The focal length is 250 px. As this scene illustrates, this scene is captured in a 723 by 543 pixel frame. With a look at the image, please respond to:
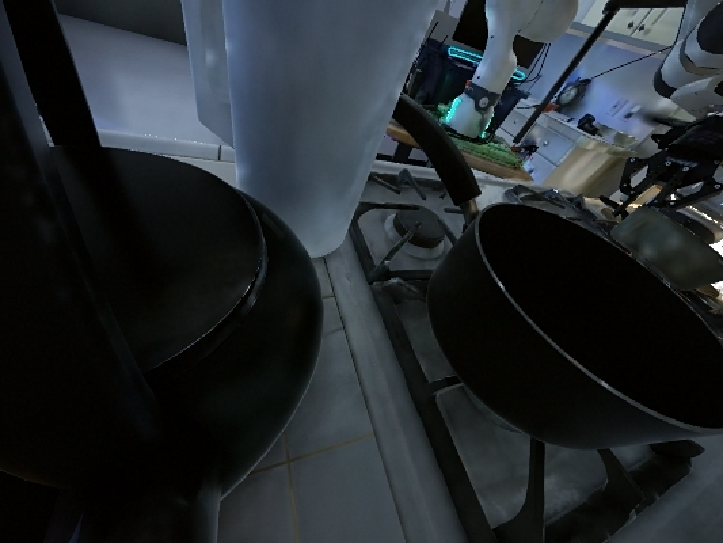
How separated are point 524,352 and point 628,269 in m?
0.180

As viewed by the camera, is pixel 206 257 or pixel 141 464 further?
pixel 206 257

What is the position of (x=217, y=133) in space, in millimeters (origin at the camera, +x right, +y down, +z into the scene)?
(-141, -132, 236)

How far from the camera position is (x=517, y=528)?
0.537 feet

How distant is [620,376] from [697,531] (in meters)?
0.125

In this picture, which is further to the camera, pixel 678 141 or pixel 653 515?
pixel 678 141

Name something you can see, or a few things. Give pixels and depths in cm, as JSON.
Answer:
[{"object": "silver pot", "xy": [639, 230], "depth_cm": 44.9}, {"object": "burner grate", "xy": [373, 273], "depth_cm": 27.5}, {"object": "black pot", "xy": [497, 295], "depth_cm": 15.6}]

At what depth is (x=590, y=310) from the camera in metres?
0.268

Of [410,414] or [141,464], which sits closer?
[141,464]

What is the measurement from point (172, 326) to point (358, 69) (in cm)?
15.7

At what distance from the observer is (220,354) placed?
0.092m

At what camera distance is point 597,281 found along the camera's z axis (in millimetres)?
260

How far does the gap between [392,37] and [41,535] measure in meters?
0.232

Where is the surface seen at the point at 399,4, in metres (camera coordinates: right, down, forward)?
(0.018, -0.134, 0.128)

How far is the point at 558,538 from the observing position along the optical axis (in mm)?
176

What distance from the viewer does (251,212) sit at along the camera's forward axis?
0.125 metres

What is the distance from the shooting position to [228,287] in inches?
3.72

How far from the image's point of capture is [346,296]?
248 millimetres
